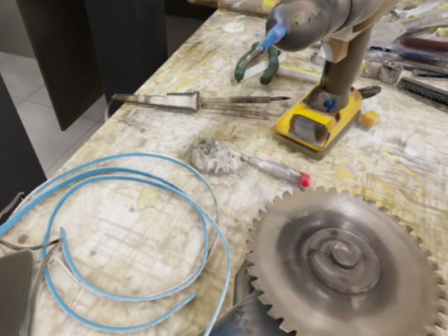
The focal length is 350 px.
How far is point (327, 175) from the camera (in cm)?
37.6
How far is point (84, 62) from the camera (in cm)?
174.2
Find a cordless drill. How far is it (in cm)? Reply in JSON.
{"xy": [345, 9], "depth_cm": 24.0}
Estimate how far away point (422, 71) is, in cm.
49.9
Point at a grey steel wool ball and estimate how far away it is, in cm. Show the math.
Location: (215, 153)
Endpoints: (188, 156), (238, 156)
Size in the image = 238 − 188 = 50 px
True size ≈ 5.4 cm
Distance = focal length × true size / size in the image = 350 × 5.4 / 50 = 37.8 cm
